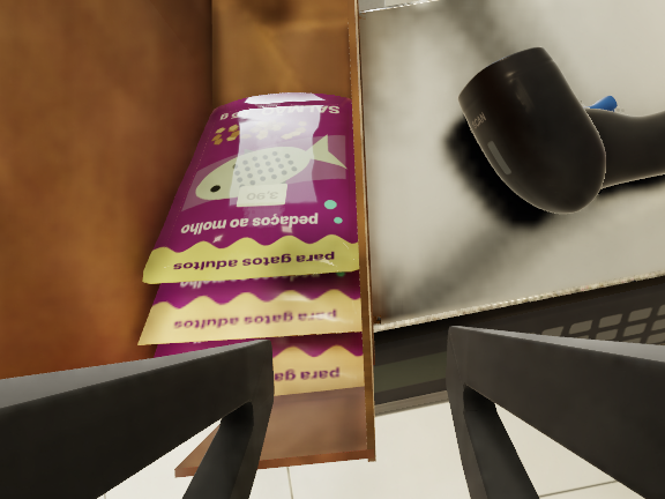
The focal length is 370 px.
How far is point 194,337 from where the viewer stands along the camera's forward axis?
163 millimetres

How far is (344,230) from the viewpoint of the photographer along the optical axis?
0.565 feet

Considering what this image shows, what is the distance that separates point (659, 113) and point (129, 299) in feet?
0.95

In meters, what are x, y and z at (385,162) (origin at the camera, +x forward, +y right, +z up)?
(0.246, 0.036, 0.058)

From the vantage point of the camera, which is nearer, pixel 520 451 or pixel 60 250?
pixel 60 250

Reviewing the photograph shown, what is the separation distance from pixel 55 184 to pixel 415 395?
0.893 ft

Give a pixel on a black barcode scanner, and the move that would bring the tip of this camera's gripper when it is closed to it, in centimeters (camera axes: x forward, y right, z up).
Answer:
[551, 135], offset (9.5, 10.5, 8.3)

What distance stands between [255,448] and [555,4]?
12.76 inches

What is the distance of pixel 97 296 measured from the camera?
14.7cm

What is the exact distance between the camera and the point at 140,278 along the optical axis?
173 mm

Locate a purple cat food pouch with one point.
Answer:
[228,222]

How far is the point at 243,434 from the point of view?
6.9 cm

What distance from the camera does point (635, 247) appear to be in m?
0.22

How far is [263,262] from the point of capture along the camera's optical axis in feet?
0.55

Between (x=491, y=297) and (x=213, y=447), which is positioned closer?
(x=213, y=447)

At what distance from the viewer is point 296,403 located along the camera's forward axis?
0.458 feet

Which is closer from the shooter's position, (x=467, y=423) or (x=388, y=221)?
(x=467, y=423)

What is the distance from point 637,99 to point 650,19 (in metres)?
0.06

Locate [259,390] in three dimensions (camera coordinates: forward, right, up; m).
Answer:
(0.074, -0.014, -0.028)
